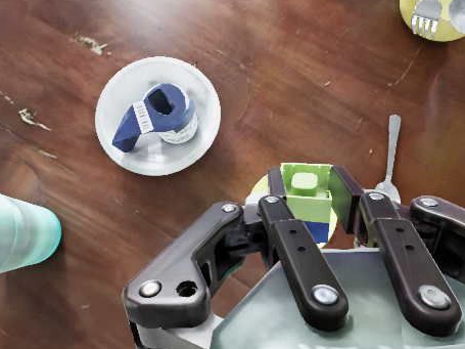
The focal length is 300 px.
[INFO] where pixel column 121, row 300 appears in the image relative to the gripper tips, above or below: below
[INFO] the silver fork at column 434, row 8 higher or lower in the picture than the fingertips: higher
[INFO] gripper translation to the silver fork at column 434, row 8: right 6.7in, then up 4.1in, then forward 8.8in
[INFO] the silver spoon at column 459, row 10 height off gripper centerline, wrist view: up 4.0in
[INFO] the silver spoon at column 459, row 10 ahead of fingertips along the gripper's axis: 8.9in
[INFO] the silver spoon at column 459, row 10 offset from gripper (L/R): right 7.9in
